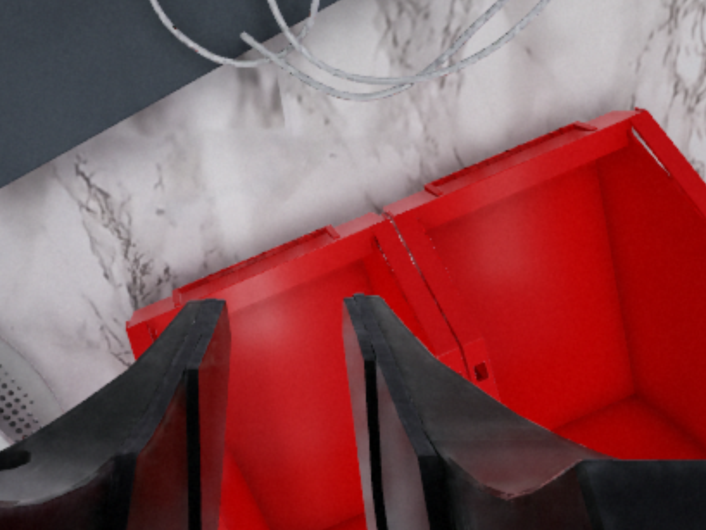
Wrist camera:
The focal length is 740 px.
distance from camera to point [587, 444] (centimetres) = 40.0
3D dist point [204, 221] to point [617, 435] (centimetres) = 24.6
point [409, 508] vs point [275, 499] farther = point [275, 499]
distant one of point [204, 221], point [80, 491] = point [204, 221]
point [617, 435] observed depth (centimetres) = 40.0
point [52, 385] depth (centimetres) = 33.1
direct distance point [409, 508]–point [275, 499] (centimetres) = 32.0
